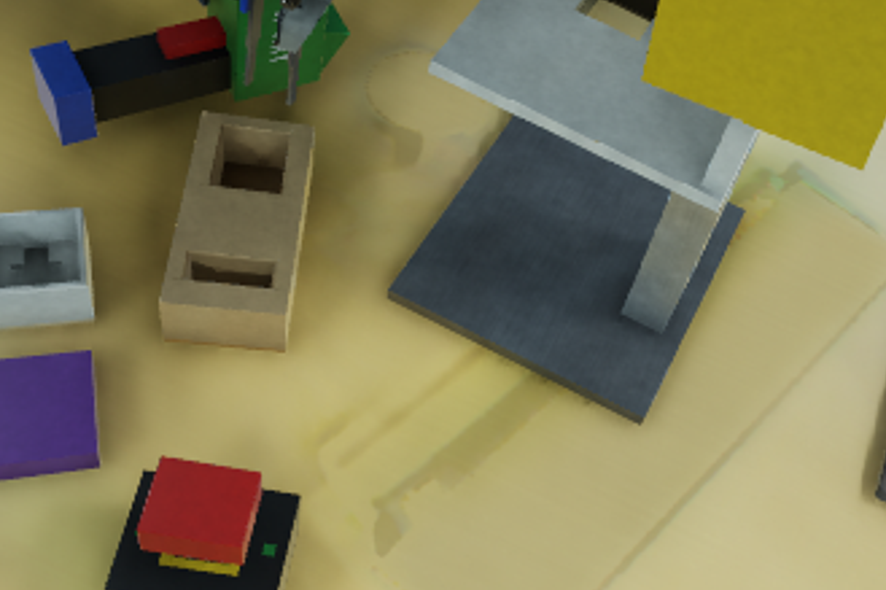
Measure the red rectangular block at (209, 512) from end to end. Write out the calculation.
Physical size ≈ 5.0 cm
Endpoints: (145, 502), (255, 520)
Apparent size = √((255 - 145)² + (520 - 502)²) = 111 px
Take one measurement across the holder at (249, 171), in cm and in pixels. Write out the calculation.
Physical size ≈ 7.3 cm
Endpoints: (175, 223), (301, 242)
Apparent size = √((301 - 175)² + (242 - 223)²) = 127 px
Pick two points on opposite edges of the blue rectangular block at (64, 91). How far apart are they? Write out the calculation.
Physical size ≈ 6.0 cm
Endpoints: (52, 43), (77, 142)
Apparent size = √((77 - 52)² + (142 - 43)²) = 102 px
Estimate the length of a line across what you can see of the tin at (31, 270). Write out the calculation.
Physical size ≈ 6.7 cm
Endpoints: (27, 210), (35, 325)
Apparent size = √((35 - 27)² + (325 - 210)²) = 115 px
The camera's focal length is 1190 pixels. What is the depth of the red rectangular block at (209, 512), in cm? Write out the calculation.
Depth = focal length · physical size / apparent size = 1190 · 5.0 / 111 = 53.6 cm
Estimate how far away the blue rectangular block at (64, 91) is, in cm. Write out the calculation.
Depth = focal length · physical size / apparent size = 1190 · 6.0 / 102 = 70.0 cm
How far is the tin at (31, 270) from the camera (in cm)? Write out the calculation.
Depth = focal length · physical size / apparent size = 1190 · 6.7 / 115 = 69.3 cm
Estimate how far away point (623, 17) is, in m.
0.961
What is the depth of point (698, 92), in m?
0.527
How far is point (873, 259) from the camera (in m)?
0.870
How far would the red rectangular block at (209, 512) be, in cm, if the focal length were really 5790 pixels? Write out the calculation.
Depth = focal length · physical size / apparent size = 5790 · 5.0 / 111 = 260.8 cm
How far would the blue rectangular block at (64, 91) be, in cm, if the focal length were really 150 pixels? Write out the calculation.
Depth = focal length · physical size / apparent size = 150 · 6.0 / 102 = 8.8 cm
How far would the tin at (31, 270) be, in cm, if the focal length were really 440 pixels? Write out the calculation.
Depth = focal length · physical size / apparent size = 440 · 6.7 / 115 = 25.6 cm
